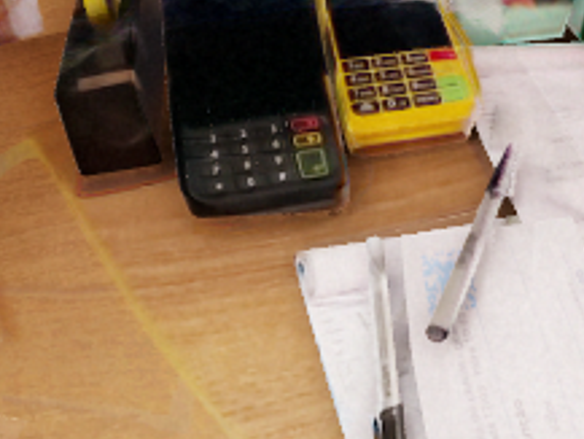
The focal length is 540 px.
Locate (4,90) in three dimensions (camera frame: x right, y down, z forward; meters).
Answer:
(-0.194, -0.075, 0.317)

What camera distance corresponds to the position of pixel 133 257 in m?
0.24

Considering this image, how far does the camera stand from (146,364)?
0.22 meters

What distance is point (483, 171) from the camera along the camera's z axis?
0.846 ft

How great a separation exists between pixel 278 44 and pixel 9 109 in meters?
0.18

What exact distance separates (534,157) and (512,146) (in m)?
0.02

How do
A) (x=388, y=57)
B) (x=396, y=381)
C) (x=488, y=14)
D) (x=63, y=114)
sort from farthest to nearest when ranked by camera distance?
(x=488, y=14) → (x=388, y=57) → (x=63, y=114) → (x=396, y=381)

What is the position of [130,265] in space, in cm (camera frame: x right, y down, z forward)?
(-7.5, 2.3, 24.3)

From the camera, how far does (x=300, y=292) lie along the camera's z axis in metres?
0.23

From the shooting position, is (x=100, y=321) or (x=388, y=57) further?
(x=388, y=57)

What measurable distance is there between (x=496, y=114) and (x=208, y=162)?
14.9 cm

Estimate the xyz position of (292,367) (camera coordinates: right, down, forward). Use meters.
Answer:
(-0.001, 0.060, 0.212)

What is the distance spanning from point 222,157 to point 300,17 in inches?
3.40

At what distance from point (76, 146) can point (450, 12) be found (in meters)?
0.22

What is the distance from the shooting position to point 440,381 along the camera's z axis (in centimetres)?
18.6

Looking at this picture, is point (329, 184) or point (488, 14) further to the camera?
point (488, 14)

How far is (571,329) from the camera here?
19.3cm

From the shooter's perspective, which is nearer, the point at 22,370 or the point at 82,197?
the point at 22,370

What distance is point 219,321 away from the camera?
0.23 m

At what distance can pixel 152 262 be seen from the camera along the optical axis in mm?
243

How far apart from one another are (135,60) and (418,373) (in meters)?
0.19

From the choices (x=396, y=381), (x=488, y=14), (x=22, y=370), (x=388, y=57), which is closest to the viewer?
(x=396, y=381)

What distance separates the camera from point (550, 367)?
0.18 m
